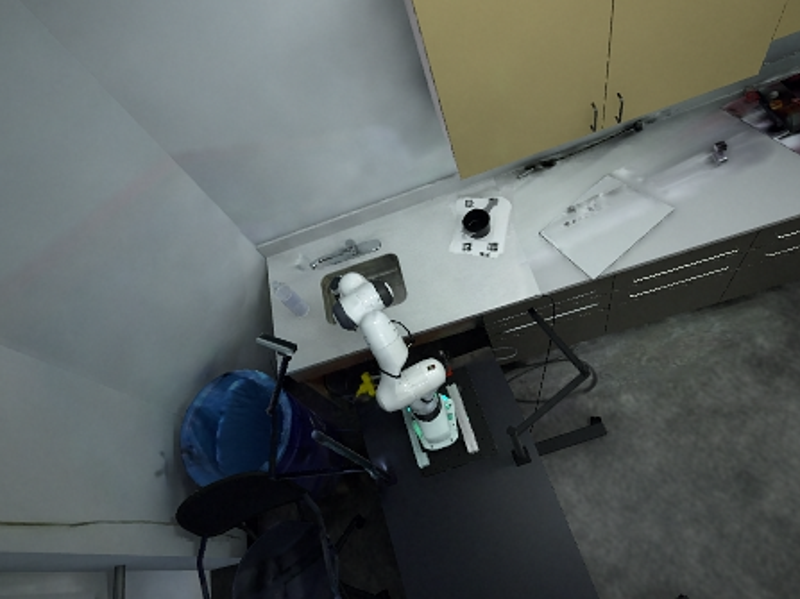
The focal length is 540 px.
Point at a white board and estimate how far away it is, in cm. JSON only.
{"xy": [607, 220], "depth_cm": 219.4}
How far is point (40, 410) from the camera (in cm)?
185.7
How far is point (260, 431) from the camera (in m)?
2.849
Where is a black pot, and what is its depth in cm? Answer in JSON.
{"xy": [476, 229], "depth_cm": 237.0}
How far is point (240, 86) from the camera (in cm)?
183.2
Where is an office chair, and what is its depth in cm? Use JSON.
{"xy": [314, 574], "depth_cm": 230.4}
